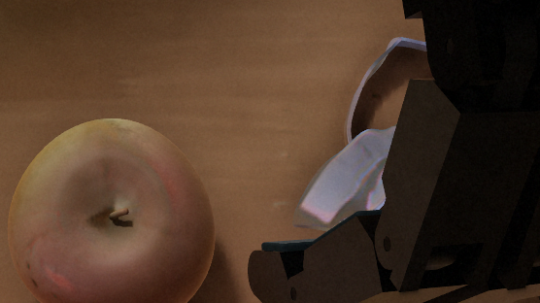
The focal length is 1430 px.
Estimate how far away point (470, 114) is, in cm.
33.5
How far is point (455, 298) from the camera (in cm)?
39.8
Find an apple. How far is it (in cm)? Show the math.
Pixel: (65, 226)
Opposite edges: (9, 210), (212, 210)
Apparent size = 212 - 9 = 203 px
Real size ≈ 7.2 cm
Distance from the camera = focal length * real size / apparent size = 1430 * 7.2 / 203 = 50.7 cm
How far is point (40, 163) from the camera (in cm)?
50.7
